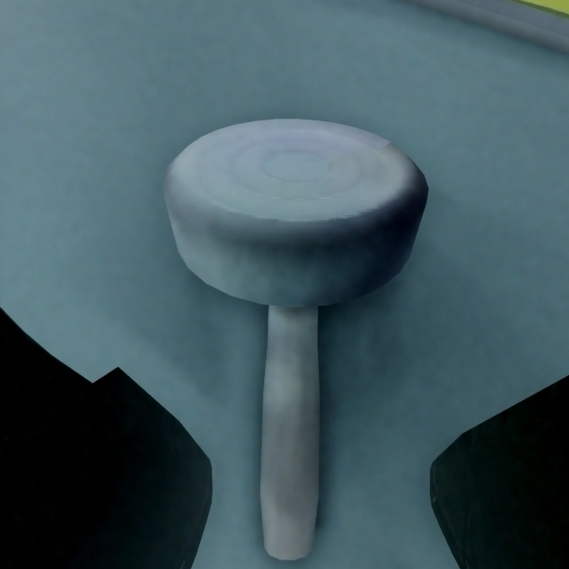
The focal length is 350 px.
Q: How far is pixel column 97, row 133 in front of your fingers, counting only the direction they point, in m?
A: The approach depth from the fingertips to pixel column 97, row 133 is about 0.081 m.
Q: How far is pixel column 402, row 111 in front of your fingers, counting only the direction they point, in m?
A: The approach depth from the fingertips to pixel column 402, row 111 is about 0.092 m.
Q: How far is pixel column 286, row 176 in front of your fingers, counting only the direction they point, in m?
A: The approach depth from the fingertips to pixel column 286, row 176 is about 0.025 m.
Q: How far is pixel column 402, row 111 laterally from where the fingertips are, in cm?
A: The lateral offset of pixel column 402, row 111 from the gripper fingertips is 4.3 cm to the right.
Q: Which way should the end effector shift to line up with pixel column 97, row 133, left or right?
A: Relative to the end effector, pixel column 97, row 133 falls on the left.
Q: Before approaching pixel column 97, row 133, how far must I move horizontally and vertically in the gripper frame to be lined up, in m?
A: The alignment correction needed for pixel column 97, row 133 in the gripper's frame is 0.092 m to the left and 0.098 m up.
